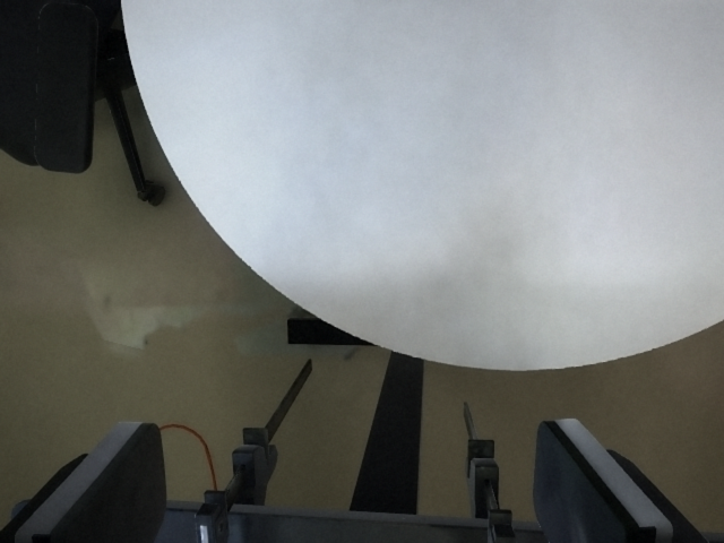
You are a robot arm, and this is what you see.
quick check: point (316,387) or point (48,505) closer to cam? point (48,505)
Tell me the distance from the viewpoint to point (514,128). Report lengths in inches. 24.5
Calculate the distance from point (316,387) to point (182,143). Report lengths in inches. 35.9
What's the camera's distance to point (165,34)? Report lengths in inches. 25.9
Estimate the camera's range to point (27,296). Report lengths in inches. 59.9
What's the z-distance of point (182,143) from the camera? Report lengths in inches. 26.5
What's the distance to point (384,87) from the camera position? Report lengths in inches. 24.9
